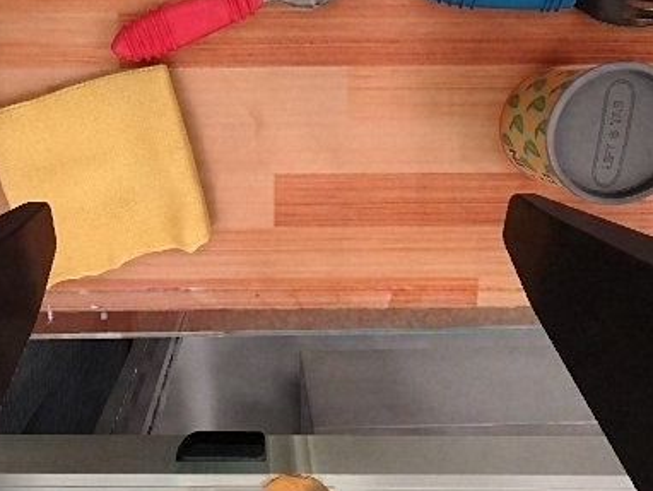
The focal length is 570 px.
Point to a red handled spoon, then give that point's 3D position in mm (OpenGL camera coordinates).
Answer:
(190, 19), at (-72, 120, -283)

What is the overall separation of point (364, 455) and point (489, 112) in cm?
23.0

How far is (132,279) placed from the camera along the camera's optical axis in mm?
331

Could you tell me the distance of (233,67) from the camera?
302 millimetres

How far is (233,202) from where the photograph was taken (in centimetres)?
32.5

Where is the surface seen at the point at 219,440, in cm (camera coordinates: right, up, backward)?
(-7.1, -12.1, -38.2)

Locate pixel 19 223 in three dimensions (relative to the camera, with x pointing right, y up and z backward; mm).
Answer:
(-51, 4, -89)

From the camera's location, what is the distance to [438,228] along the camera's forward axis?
0.344 metres

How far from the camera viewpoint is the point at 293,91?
310 mm

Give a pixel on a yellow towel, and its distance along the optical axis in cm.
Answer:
(125,125), 29.1 cm

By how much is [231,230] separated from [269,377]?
1.442 ft

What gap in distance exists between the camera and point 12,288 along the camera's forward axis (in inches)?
3.43

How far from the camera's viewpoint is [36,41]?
0.932 ft

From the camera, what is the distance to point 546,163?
0.947ft

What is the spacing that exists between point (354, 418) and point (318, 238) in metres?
0.313

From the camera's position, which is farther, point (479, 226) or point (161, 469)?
point (161, 469)
